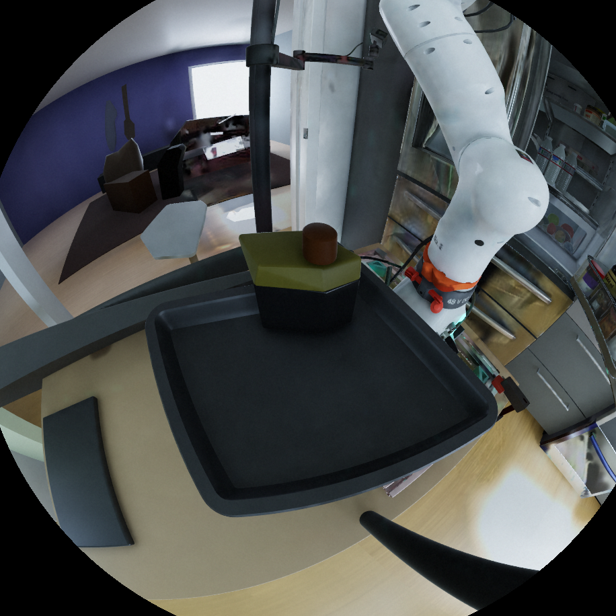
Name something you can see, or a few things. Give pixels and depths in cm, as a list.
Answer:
- dark grey slab (87, 423): 32.5 cm
- green black box (284, 279): 25.9 cm
- crisper drawer (569, 224): 48.3 cm
- light grey stool (167, 229): 96.3 cm

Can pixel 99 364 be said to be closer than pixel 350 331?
No

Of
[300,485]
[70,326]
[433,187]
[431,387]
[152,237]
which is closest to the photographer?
[300,485]

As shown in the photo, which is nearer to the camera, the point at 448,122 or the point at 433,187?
the point at 448,122

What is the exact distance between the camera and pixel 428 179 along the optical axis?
762 millimetres

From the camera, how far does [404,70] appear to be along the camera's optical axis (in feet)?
1.987

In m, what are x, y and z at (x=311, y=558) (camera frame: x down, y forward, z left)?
(0.414, 0.237, 0.004)

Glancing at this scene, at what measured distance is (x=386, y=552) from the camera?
24.50 inches

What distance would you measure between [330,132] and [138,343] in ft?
4.057

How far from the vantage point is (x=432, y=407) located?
0.862 ft

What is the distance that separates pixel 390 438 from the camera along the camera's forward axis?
0.796ft

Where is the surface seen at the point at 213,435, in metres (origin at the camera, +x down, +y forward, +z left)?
(0.151, 0.241, 0.114)

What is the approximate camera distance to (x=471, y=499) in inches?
28.38

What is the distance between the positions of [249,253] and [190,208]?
1.097 m

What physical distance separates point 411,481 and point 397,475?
182 millimetres

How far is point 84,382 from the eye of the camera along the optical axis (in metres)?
0.401

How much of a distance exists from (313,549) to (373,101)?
157.7 cm

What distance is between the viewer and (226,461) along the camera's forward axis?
223mm
